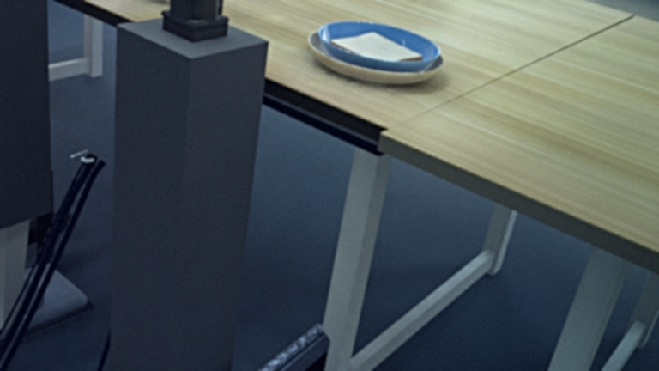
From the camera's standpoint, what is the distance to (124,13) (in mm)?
1271

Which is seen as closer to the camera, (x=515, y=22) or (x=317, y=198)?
(x=515, y=22)

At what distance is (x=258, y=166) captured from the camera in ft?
8.239

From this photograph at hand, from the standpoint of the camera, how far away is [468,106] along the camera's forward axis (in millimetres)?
1121

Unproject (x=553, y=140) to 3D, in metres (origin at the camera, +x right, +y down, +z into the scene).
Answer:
(0.307, -0.062, 1.054)

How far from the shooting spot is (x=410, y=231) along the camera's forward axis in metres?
2.283

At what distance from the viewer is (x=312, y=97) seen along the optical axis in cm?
106.7

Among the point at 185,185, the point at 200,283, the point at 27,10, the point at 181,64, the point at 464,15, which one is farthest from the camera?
the point at 464,15

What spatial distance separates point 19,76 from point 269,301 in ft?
2.708

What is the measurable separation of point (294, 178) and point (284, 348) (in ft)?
2.740

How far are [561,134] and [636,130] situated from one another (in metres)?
0.143

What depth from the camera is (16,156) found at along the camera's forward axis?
1.388 meters

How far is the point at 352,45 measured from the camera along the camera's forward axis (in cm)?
121.1

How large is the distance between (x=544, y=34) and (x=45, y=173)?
1.019m

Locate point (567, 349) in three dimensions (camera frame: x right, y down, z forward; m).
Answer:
(0.364, 0.251, 1.174)

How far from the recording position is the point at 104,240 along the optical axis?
78.91 inches

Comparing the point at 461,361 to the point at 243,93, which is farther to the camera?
the point at 461,361

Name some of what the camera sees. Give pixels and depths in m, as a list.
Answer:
- plate [329, 63]: 1.146 m
